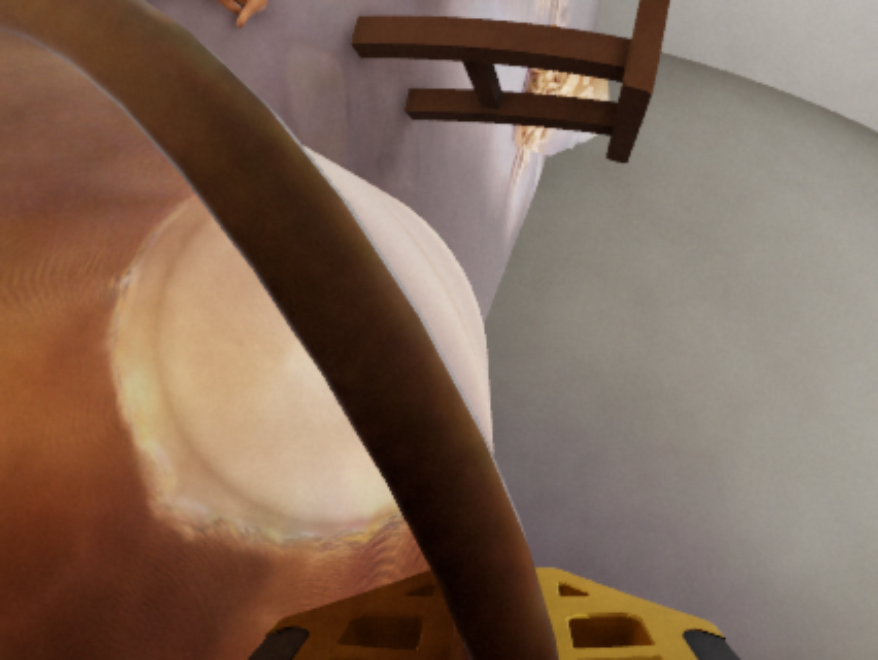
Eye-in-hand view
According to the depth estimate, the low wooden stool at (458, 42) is 0.370 m from the camera.
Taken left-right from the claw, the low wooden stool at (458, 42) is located 0.036 m to the left.
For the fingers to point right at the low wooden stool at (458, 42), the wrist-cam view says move up.
